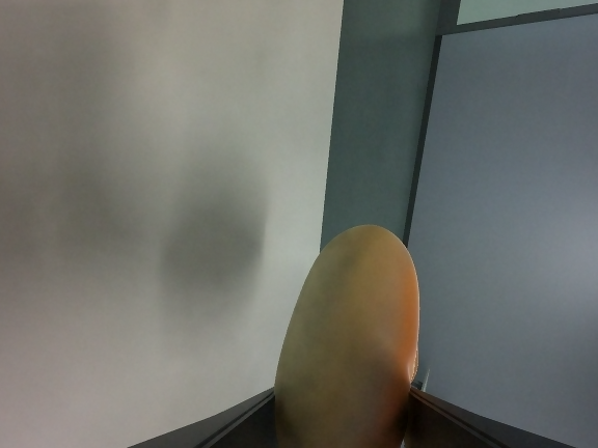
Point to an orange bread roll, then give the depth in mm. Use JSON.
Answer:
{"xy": [344, 355], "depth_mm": 63}

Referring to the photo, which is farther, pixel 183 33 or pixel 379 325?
pixel 183 33

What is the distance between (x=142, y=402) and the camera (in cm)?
17.4

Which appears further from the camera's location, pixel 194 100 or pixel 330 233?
pixel 330 233

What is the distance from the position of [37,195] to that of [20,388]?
8.3 cm

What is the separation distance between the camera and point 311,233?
0.29 meters

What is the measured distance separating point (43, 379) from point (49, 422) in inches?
0.93

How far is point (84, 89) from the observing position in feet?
0.41

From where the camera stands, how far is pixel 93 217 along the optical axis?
5.42 inches

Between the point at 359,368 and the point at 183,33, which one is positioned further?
the point at 183,33

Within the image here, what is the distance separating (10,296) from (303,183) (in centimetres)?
19.7

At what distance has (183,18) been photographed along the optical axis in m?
0.15

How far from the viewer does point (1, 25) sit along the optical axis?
10.7 cm

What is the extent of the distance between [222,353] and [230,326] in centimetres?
2.1

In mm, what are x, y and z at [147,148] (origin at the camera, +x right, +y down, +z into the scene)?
(-76, -39, 150)

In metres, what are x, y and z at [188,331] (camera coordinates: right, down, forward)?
(-0.071, 0.073, 0.190)

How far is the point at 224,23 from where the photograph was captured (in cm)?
16.9

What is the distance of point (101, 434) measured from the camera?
0.16 m
